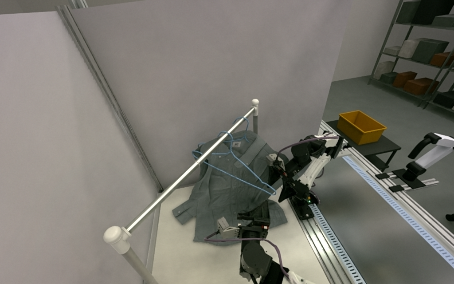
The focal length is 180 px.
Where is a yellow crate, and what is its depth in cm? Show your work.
Location: (356, 130)
Edge pixels: (351, 139), (367, 114)
Apparent span = √((367 − 351)² + (139 − 114)²) = 30 px
True span ≈ 31.6 cm
Distance = focal length × true span ÷ apparent span = 180 × 31.6 ÷ 30 = 189.6 cm
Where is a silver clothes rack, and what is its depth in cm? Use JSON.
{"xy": [117, 240], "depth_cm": 35.3}
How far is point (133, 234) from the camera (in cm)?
76.8
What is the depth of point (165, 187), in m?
1.179
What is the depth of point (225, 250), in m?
0.828
